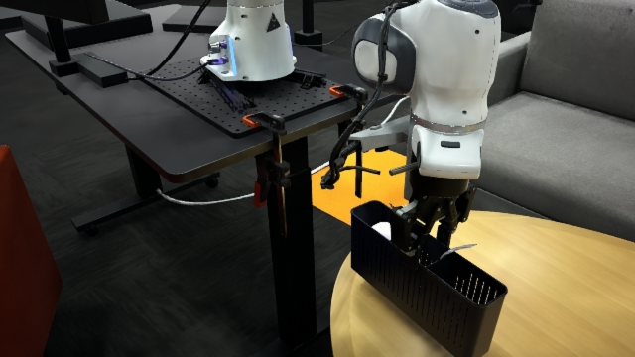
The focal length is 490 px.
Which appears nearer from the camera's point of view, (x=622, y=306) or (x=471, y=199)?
(x=471, y=199)

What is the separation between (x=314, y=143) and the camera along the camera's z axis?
255.4cm

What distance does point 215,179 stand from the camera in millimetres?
2159

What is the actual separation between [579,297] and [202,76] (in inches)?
34.00

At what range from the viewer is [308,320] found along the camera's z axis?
1.319m

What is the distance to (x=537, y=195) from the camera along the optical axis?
1.385 metres

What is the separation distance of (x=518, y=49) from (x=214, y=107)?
1.330 meters

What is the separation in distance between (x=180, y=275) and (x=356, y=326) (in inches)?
42.38

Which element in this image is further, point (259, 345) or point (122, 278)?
point (122, 278)

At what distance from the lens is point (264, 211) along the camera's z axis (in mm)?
2024

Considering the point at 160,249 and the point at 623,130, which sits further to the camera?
the point at 160,249

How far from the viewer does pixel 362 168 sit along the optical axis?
23.07 inches

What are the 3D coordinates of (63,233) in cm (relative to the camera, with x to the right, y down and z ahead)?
(-98.6, 21.4, 192.5)

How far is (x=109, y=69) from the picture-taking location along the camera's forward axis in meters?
1.162

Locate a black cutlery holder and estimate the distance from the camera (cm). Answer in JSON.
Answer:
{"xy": [376, 265], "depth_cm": 76.2}

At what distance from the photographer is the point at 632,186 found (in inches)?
52.26

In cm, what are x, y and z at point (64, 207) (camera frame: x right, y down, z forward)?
(-106.2, 12.3, 208.2)

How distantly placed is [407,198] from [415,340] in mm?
1079
